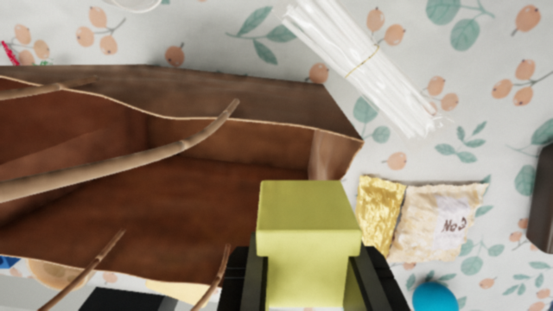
1. Could you tell me how far apart the white straws seen at x=352, y=62 and the small yellow cube seen at x=313, y=263 really are? Use a full sentence.
distance from the white straws seen at x=352, y=62 to the small yellow cube seen at x=313, y=263 is roughly 10.4 inches
2. camera to the beige snack bag seen at x=450, y=206 distance pls
Use a full sentence.
The beige snack bag seen at x=450, y=206 sits 14.6 inches from the camera.
3. is the camera less than 2 inches away from the small yellow cube seen at x=313, y=263
(yes/no)
No.
